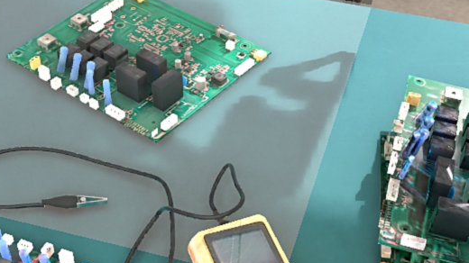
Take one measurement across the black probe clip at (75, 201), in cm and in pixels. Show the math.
Actual size ≈ 5.4 cm
Endpoints: (41, 201), (107, 201)
Size in the image = 107 - 41 = 66 px
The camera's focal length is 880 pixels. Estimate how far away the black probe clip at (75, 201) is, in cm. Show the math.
Distance = focal length × actual size / size in the image = 880 × 5.4 / 66 = 72.0 cm
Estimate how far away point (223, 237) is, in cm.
65.9
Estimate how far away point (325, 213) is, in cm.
71.8
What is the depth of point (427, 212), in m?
0.669
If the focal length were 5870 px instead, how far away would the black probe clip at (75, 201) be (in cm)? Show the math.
Distance = focal length × actual size / size in the image = 5870 × 5.4 / 66 = 480.3 cm
